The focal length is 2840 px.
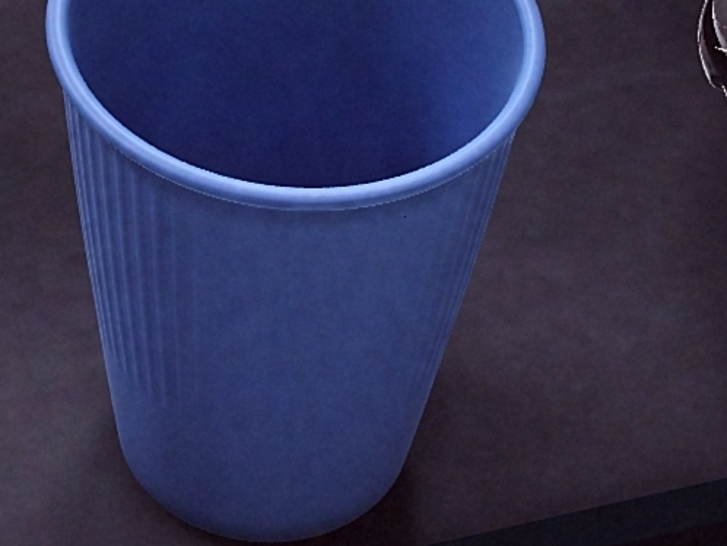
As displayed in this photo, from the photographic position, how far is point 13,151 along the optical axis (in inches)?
23.78

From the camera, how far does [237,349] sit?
48.4 centimetres

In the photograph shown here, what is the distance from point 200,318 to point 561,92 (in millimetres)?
173

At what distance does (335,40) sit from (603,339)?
0.315 feet

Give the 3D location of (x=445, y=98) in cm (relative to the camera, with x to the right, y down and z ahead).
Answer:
(1.5, -3.2, 51.7)

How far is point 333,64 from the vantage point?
20.84 inches

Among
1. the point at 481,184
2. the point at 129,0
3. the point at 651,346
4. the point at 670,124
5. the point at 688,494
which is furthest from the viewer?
the point at 670,124

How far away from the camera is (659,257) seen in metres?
0.598

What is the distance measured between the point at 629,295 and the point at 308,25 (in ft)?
0.345

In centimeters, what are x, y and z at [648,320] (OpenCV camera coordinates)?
(5.9, 1.0, 58.6)

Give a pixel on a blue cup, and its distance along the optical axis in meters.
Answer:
(304, 266), 0.465 meters

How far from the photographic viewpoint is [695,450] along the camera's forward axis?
0.563 m

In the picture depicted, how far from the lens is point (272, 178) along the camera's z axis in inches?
21.59

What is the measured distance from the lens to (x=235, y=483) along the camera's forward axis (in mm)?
519

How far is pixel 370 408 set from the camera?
19.91 inches

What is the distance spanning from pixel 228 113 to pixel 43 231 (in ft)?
0.230

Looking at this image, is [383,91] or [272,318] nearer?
[272,318]

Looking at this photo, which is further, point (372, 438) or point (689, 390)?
point (689, 390)
